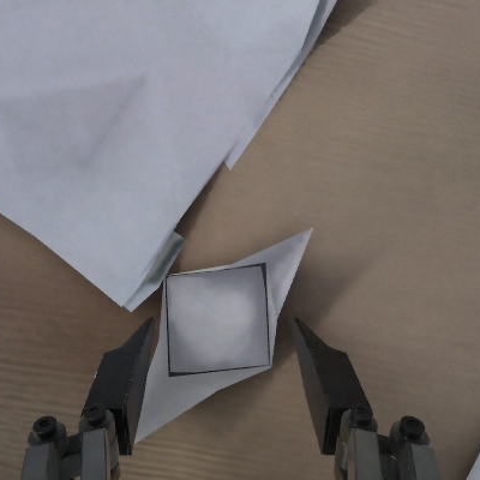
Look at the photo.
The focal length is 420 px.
In the picture from the camera on the wrist, what's the up/down difference between the spot at column 405, row 353 and the gripper's direction line?
[1] up: 2.3 centimetres
[2] down: 2.3 centimetres
-> [2] down: 2.3 centimetres
How far left or right of the fingertips is the spot at column 405, row 353?
[1] left: 8.8 centimetres
[2] right: 8.8 centimetres
-> [2] right: 8.8 centimetres
Q: in the gripper's own frame, how should the end effector translate to align with the spot at column 372, row 107?
[1] right: 7.3 centimetres, down: 8.5 centimetres
[2] right: 7.3 centimetres, up: 8.5 centimetres
[3] left: 7.3 centimetres, up: 8.5 centimetres
[4] left: 7.3 centimetres, down: 8.5 centimetres
-> [2] right: 7.3 centimetres, up: 8.5 centimetres
